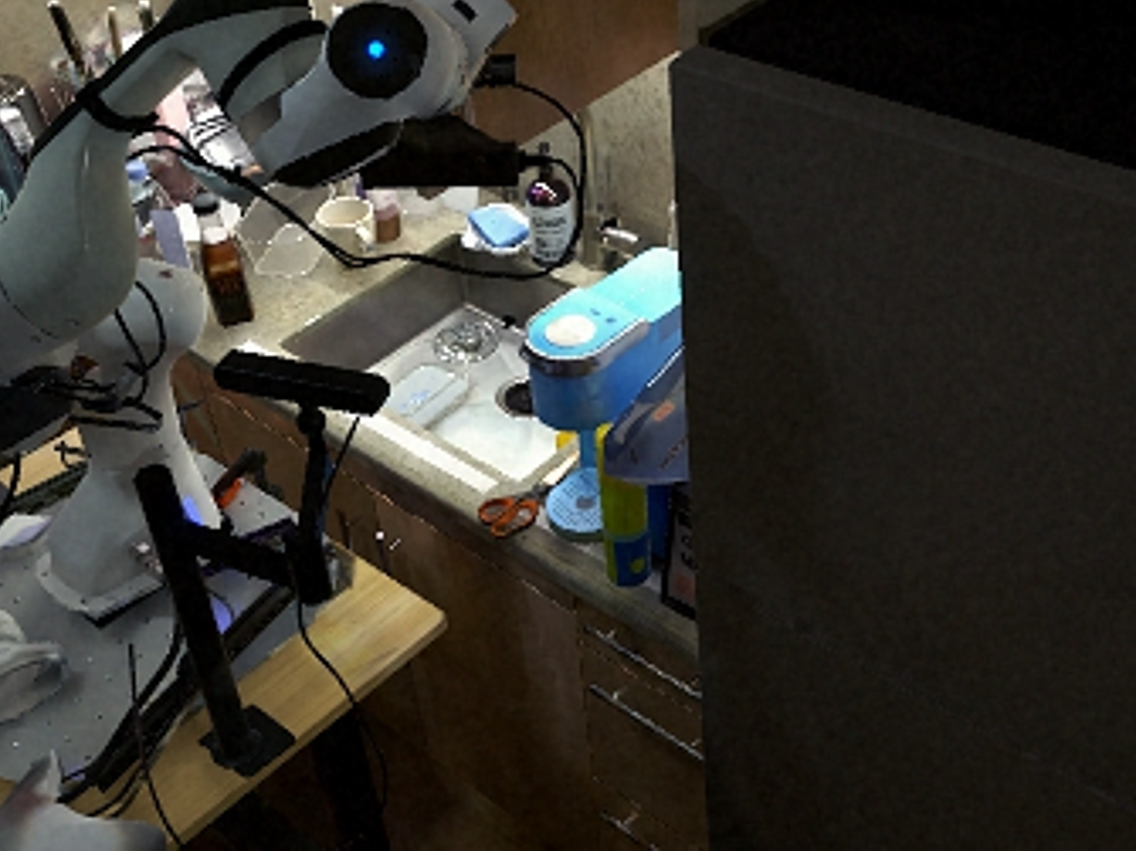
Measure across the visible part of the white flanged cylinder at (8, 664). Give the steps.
Real size ≈ 12.0 cm
Opposite edges: (8, 613), (8, 721)
Apparent size = 721 - 613 = 108 px
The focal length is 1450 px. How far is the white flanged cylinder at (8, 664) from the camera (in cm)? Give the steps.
Distance = focal length · real size / apparent size = 1450 · 12.0 / 108 = 161.1 cm
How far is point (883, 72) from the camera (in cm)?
103.5
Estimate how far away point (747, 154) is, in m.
1.07
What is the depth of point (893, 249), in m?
1.02
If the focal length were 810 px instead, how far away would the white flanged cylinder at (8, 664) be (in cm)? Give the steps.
Distance = focal length · real size / apparent size = 810 · 12.0 / 108 = 90.0 cm
